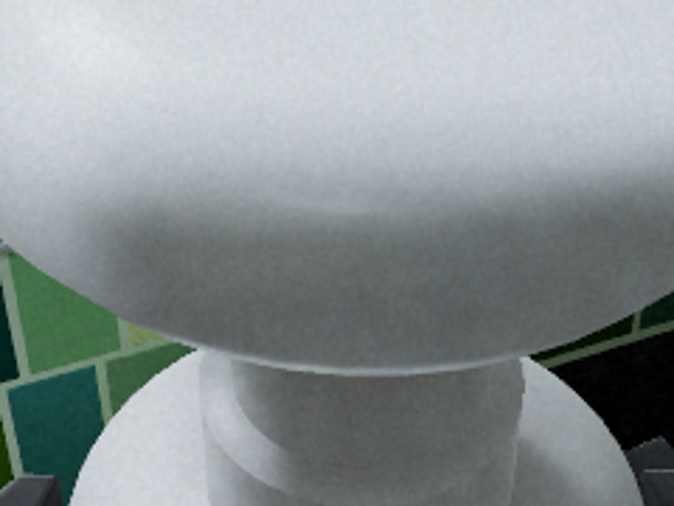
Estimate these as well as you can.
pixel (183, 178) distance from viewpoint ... 6.3 centimetres.
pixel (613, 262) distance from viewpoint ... 6.5 centimetres.
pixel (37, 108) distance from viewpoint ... 6.6 centimetres.
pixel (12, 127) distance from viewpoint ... 6.7 centimetres.
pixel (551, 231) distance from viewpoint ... 6.3 centimetres.
